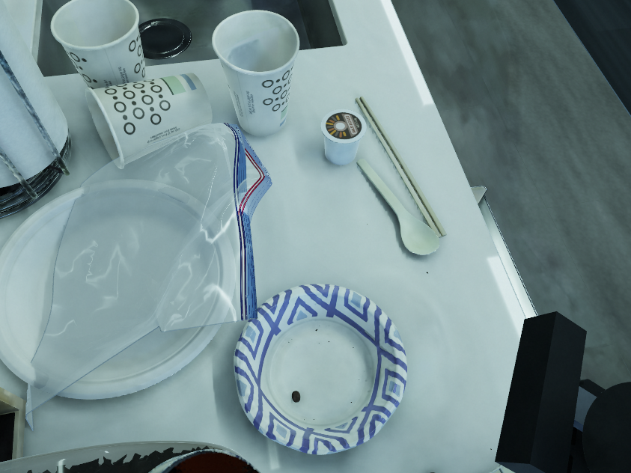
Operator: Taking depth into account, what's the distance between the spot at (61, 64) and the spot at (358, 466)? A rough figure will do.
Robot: about 74 centimetres
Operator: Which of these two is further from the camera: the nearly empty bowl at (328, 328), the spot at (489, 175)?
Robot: the spot at (489, 175)
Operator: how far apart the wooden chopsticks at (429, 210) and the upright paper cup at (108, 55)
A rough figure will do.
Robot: about 38 centimetres
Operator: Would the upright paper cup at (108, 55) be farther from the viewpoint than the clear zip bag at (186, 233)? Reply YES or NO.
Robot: YES
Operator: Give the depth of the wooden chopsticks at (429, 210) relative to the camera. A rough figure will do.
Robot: about 57 centimetres
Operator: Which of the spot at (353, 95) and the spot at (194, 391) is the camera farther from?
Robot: the spot at (353, 95)
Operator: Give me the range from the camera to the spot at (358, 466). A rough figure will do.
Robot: about 44 centimetres
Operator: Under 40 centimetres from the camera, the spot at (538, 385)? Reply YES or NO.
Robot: YES
